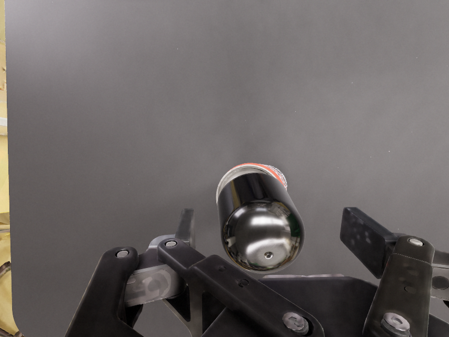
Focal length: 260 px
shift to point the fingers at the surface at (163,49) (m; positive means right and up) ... [-0.100, 0.138]
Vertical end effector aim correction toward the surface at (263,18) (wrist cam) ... up
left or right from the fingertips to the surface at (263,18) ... right
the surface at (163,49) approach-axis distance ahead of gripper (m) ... 0.248
